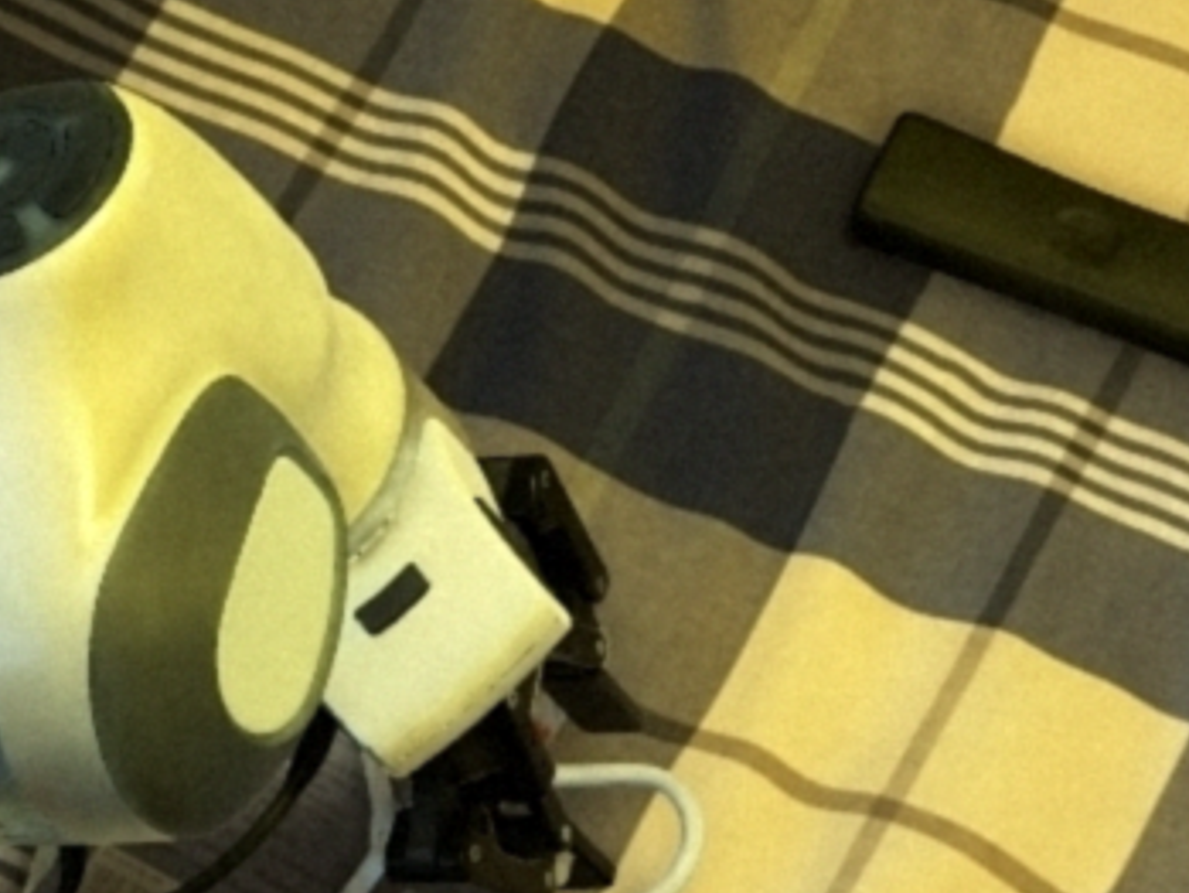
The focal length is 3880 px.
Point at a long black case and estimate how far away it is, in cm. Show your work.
Position in the image: (1098, 240)
Edge pixels: (1095, 329), (1142, 208)
Apparent size = √((1142 - 1095)² + (329 - 208)²) = 130 px
True size ≈ 4.7 cm
Distance from the camera = focal length × true size / apparent size = 3880 × 4.7 / 130 = 140.3 cm
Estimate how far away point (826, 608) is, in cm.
130.1
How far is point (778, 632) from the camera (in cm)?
130.0
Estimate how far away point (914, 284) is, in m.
1.367
